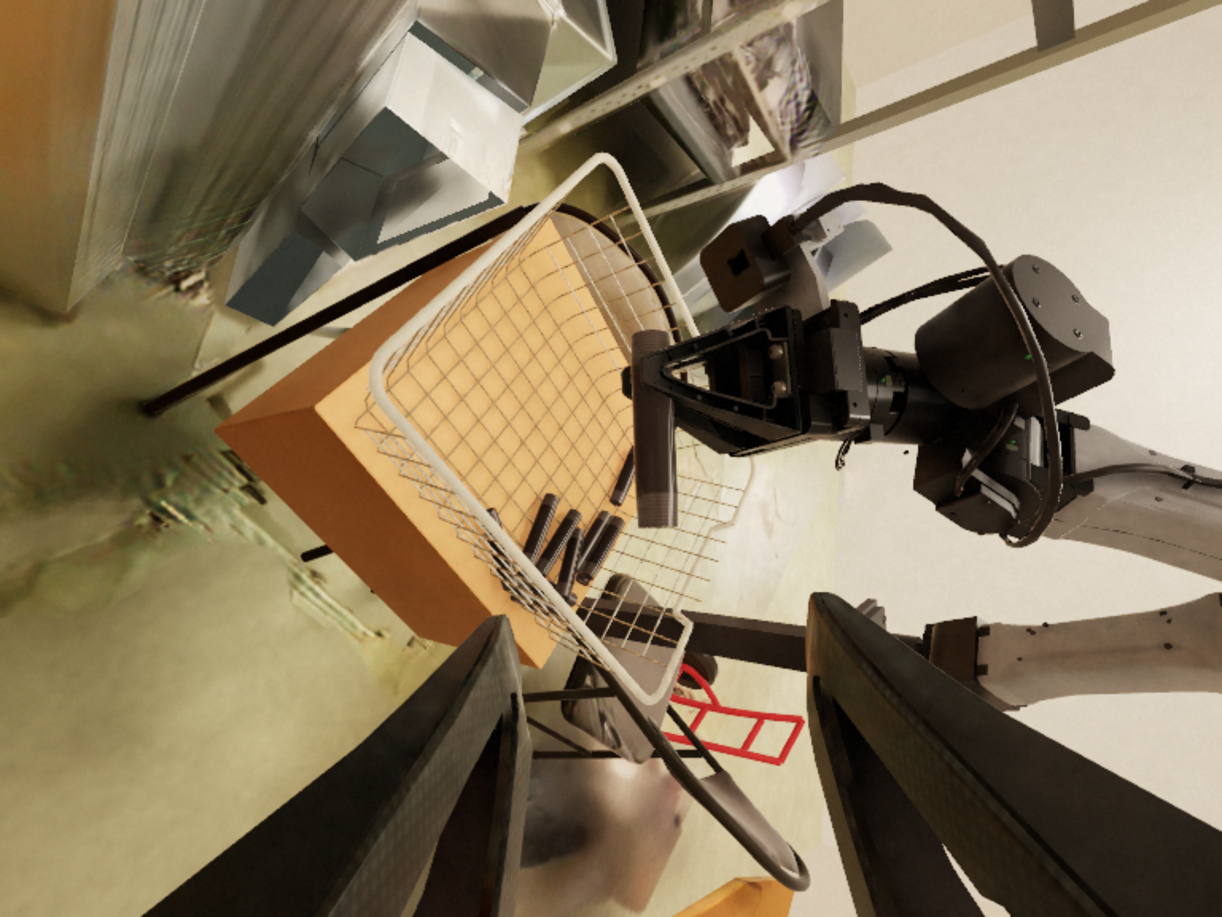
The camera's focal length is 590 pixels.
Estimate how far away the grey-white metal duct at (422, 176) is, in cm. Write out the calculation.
Physical size ≈ 20.4 cm
Edges: (343, 115), (474, 216)
Apparent size = sqrt((474 - 343)^2 + (216 - 115)^2) = 165 px
Depth = focal length * physical size / apparent size = 590 * 20.4 / 165 = 72.9 cm
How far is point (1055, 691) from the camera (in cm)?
51.3
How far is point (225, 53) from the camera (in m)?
0.580
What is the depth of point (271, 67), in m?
0.597
